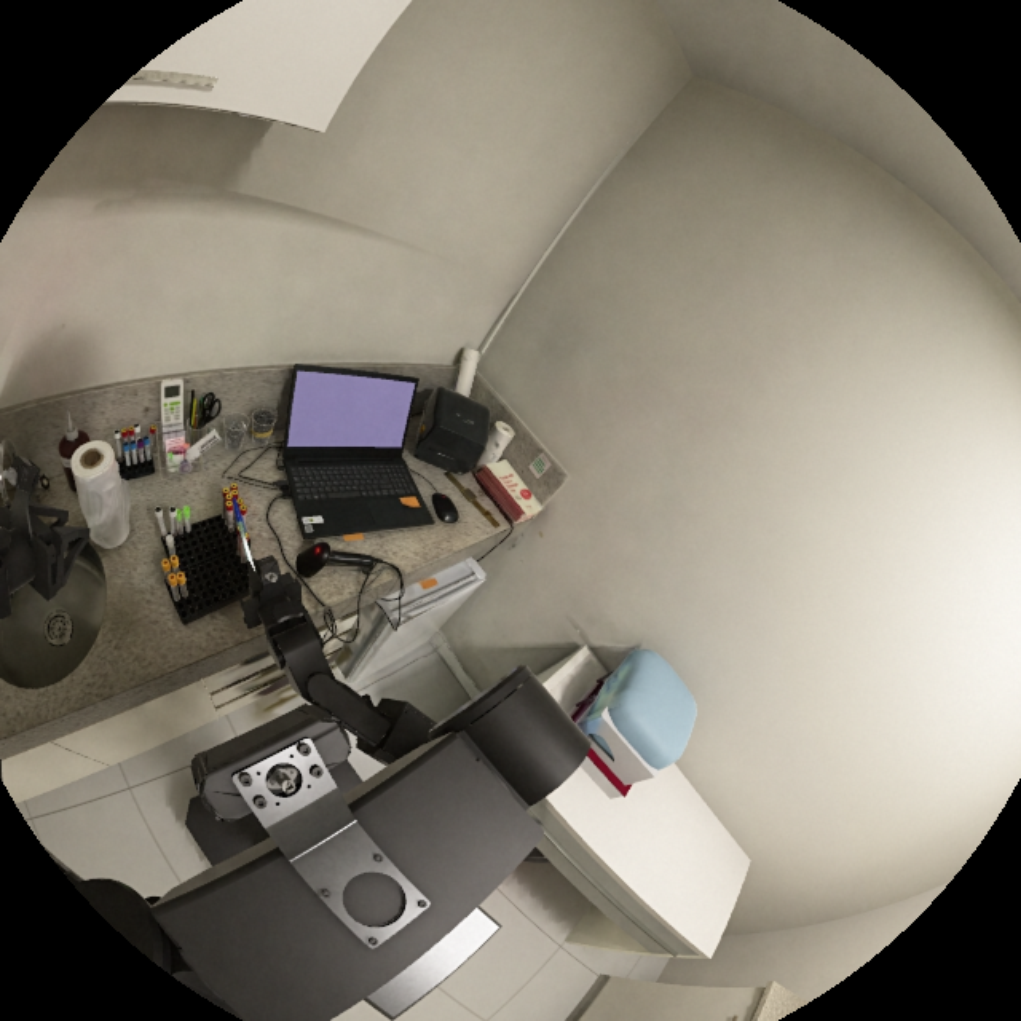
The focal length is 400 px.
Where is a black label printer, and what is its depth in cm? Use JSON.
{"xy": [457, 431], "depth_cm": 110.7}
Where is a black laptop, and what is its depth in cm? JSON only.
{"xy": [346, 409], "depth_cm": 94.9}
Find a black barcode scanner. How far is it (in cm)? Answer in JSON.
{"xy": [305, 560], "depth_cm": 73.7}
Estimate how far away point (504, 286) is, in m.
1.113
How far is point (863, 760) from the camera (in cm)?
67.6
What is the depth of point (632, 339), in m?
1.000
